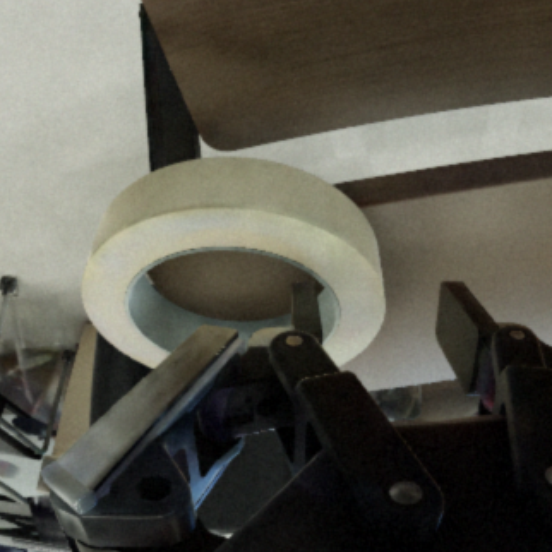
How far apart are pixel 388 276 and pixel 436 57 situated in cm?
14.1

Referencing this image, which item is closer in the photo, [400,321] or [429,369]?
[400,321]

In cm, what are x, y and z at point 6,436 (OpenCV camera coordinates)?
(-89.8, 53.7, 147.2)

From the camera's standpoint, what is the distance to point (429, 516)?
0.06 meters

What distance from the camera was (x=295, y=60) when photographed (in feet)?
0.87

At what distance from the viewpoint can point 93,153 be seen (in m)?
1.18

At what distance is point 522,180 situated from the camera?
165 millimetres

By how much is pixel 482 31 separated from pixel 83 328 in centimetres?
178.5

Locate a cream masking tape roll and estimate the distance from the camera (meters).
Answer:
(151, 225), 0.150 meters

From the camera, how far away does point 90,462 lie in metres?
0.07

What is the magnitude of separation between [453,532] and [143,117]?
1.15 metres

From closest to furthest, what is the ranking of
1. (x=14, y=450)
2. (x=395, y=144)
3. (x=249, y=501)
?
1. (x=249, y=501)
2. (x=395, y=144)
3. (x=14, y=450)

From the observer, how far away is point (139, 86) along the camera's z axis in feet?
3.39

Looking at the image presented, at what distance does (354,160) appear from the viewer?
1182mm

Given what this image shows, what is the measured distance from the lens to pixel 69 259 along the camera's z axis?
148.9 centimetres

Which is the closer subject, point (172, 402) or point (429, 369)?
point (172, 402)

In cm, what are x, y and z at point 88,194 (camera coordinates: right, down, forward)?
(-50.1, -21.7, 128.1)

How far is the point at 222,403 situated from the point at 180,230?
0.06 metres
